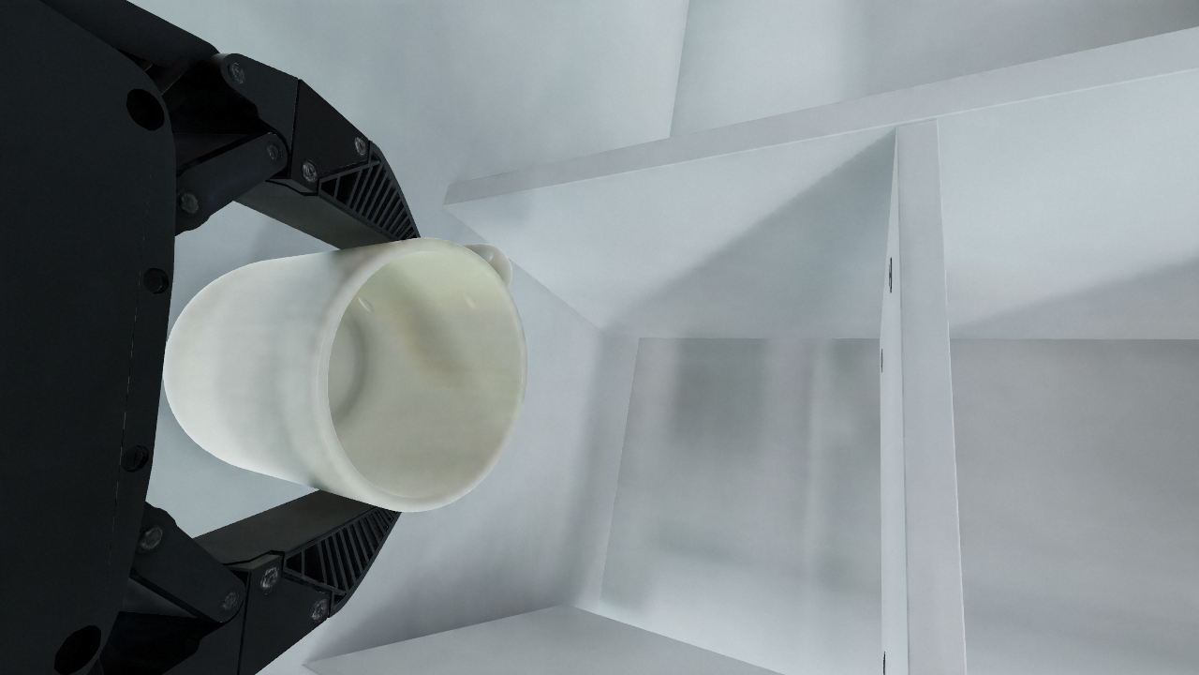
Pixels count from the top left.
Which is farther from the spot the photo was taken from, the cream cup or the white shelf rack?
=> white shelf rack
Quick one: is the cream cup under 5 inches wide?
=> yes
